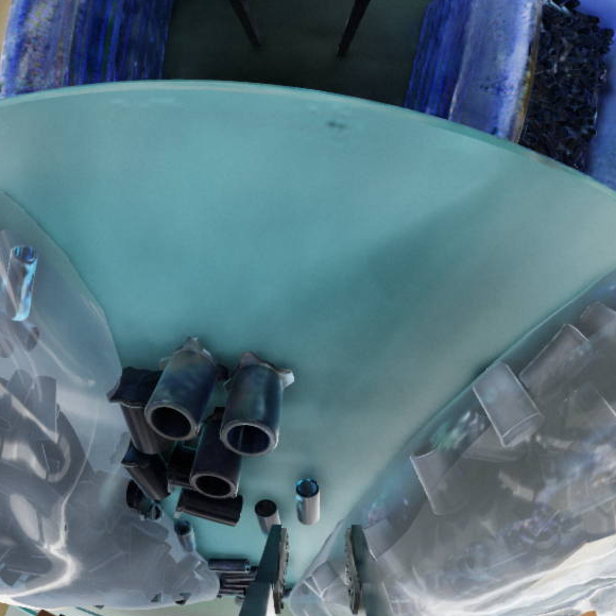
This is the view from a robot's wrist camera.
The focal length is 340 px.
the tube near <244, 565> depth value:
0.206 metres
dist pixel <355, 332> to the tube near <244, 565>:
0.211 metres
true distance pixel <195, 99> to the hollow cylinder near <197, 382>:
0.094 metres
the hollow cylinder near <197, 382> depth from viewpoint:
0.113 metres
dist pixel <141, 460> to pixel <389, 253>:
0.136 metres
